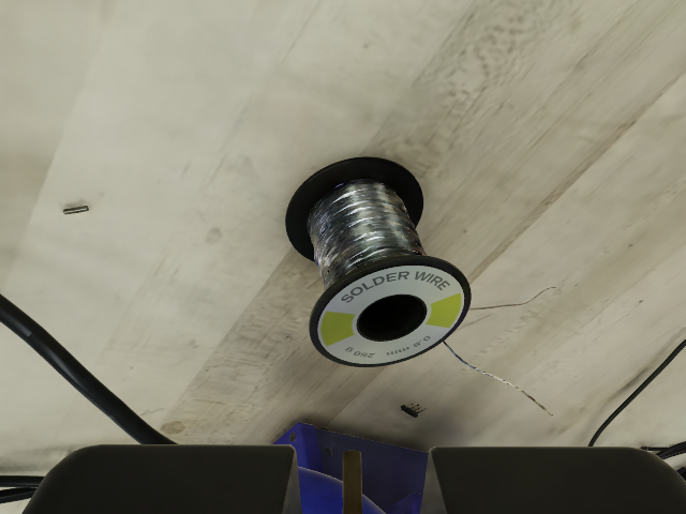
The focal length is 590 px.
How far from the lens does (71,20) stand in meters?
0.161

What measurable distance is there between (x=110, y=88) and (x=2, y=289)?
98 millimetres

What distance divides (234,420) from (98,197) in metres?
0.163

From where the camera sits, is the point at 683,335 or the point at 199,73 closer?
the point at 199,73

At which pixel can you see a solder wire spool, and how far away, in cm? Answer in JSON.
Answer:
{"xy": [402, 311], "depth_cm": 20.9}

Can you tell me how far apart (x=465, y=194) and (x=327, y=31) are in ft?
0.301

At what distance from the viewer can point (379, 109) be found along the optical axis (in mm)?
202

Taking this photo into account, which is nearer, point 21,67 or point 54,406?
point 21,67

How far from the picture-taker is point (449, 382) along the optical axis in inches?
13.42

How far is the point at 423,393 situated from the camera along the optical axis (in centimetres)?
34.3

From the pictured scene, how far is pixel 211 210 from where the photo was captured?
0.712 feet

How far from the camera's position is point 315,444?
0.319 metres

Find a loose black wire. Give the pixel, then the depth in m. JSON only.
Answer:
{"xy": [602, 426], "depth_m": 0.393}

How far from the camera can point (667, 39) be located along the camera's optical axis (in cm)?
20.7

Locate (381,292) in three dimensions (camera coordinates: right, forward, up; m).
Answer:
(0.012, 0.185, -0.011)

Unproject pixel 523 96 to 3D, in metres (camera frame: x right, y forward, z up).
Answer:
(0.065, 0.211, 0.058)

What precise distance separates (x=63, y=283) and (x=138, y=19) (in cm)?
11.1

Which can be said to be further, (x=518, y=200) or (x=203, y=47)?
(x=518, y=200)

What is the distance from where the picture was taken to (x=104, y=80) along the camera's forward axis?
175mm
